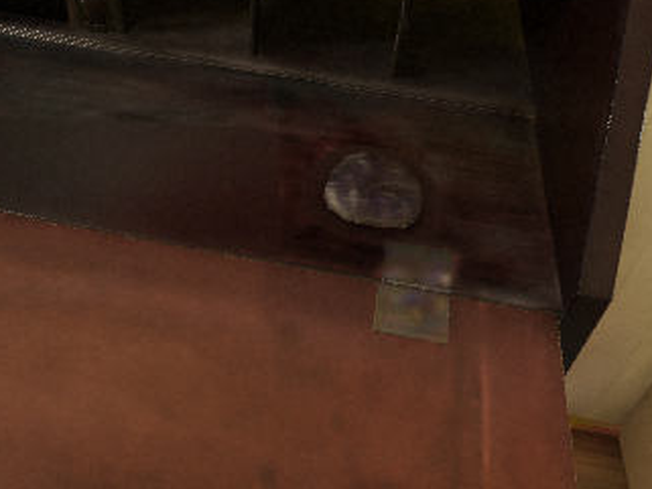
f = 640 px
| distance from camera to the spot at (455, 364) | 13.4 inches |
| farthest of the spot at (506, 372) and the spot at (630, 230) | the spot at (630, 230) |
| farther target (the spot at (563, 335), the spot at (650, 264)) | the spot at (650, 264) |
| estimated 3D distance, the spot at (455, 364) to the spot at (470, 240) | 4.0 inches |
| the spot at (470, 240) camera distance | 16.3 inches |
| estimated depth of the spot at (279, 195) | 16.9 inches |
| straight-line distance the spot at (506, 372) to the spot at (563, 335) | 2.6 inches |
